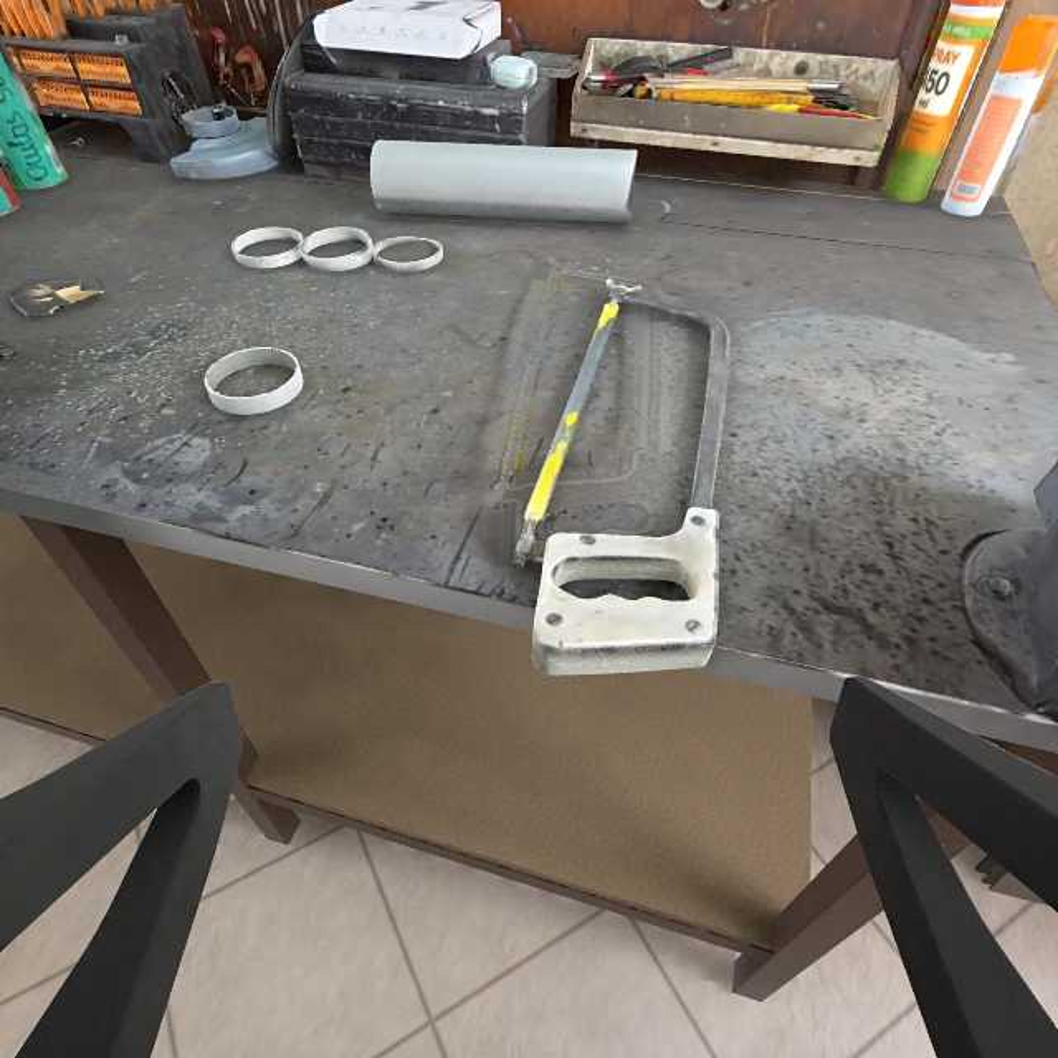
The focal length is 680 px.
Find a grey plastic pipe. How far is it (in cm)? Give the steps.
Position in the image: (506, 182)
Edge pixels: (370, 175), (632, 186)
Apparent size = √((632 − 370)² + (186 − 175)²) = 262 px
Physical size ≈ 29.6 cm
Depth = focal length × physical size ÷ apparent size = 680 × 29.6 ÷ 262 = 76.8 cm
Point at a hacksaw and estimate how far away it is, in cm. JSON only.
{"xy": [567, 648], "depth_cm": 36.1}
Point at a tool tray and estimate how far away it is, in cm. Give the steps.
Position in the image: (673, 124)
Edge pixels: (730, 151), (739, 48)
Apparent size = √((739 − 730)² + (151 − 48)²) = 103 px
Physical size ≈ 12.2 cm
Depth = focal length × physical size ÷ apparent size = 680 × 12.2 ÷ 103 = 80.5 cm
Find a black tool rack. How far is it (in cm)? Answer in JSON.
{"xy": [162, 52], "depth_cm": 89.7}
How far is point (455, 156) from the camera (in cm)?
76.1
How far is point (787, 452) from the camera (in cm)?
51.6
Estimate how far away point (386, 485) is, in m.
0.49
